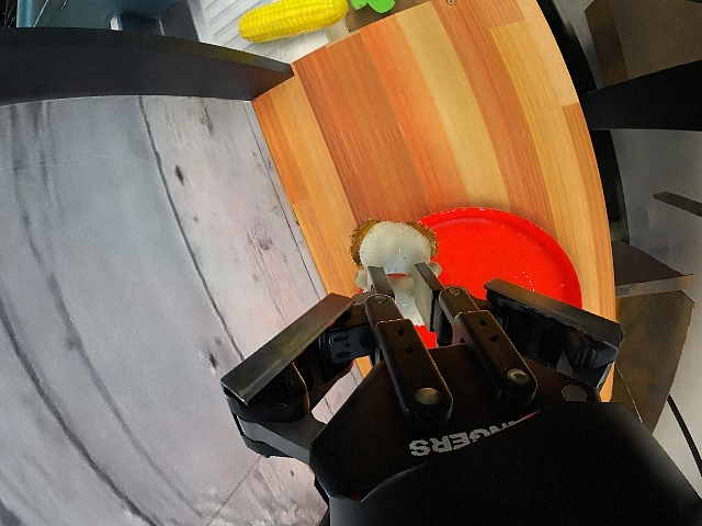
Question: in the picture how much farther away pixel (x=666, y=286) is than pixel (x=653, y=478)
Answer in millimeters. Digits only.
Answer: 304

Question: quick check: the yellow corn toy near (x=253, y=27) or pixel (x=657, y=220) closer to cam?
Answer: yellow corn toy near (x=253, y=27)

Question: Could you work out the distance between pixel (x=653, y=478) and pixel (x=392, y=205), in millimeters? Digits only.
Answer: 237

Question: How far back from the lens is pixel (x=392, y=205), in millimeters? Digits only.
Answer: 249

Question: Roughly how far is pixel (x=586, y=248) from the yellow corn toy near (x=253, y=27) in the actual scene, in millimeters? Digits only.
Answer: 307

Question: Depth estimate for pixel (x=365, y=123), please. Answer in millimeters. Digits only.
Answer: 232

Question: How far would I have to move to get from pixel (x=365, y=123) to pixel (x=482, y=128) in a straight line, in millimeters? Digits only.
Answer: 86

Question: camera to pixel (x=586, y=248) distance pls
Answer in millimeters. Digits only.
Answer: 207

